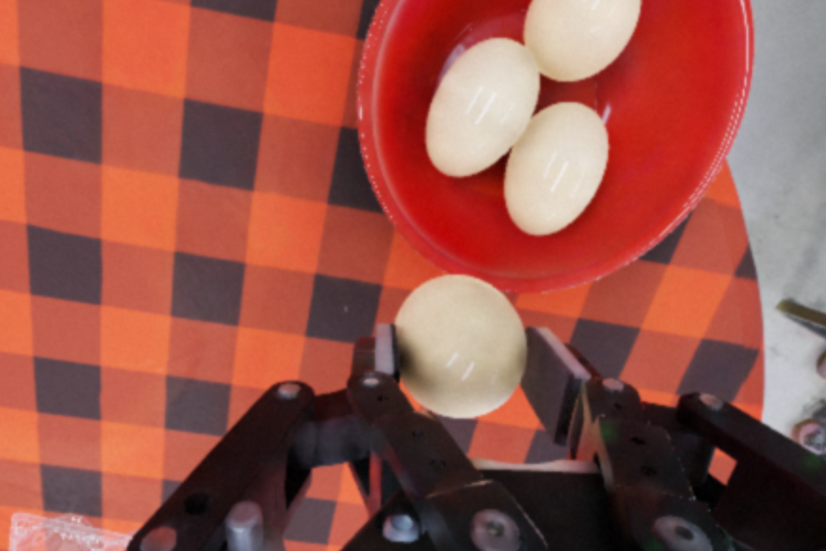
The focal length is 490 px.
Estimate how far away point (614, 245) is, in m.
0.236
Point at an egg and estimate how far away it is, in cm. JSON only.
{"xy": [451, 328], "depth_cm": 14.4}
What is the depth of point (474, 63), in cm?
21.3
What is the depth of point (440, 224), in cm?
25.3
